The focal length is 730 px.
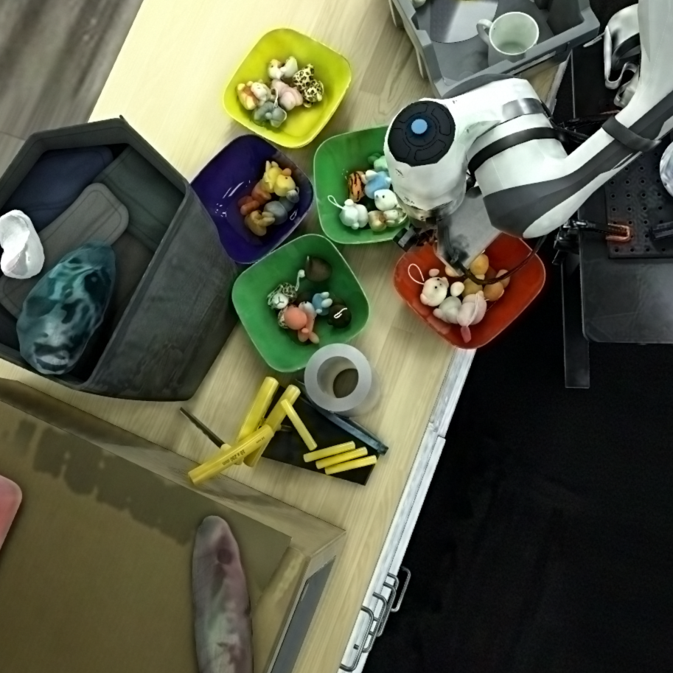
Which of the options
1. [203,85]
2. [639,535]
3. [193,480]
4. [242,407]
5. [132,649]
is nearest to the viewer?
[132,649]

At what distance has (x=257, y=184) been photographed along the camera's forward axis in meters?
1.281

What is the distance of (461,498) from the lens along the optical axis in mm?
2038

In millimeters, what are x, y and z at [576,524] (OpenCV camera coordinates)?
(625, 488, 1986)

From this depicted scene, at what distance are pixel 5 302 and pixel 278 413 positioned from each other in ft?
1.441

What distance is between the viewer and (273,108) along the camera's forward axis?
1.303m

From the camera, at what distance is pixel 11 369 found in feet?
4.386

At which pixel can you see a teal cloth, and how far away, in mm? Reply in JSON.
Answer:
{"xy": [52, 333], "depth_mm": 949}

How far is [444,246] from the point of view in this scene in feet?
2.950

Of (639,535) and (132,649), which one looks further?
(639,535)

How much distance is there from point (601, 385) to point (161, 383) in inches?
52.42

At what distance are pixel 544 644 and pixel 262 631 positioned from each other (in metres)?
1.313

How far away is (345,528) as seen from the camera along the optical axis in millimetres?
1205

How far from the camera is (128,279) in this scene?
104.4 centimetres

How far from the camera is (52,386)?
131.9cm

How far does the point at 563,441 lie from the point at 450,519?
369 mm

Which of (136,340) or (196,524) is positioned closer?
(196,524)

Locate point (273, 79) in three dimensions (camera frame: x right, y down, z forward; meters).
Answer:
(-0.118, -0.479, 1.334)
